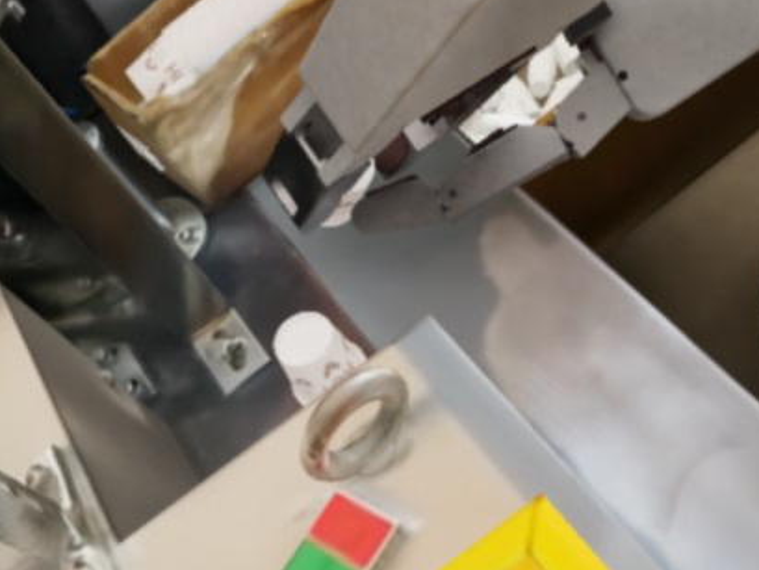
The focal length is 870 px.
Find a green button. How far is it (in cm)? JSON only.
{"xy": [320, 565], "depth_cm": 30.0}
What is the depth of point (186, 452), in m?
0.575
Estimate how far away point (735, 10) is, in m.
0.452
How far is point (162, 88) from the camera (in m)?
0.655
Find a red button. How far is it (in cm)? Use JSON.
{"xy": [338, 528], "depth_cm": 30.4}
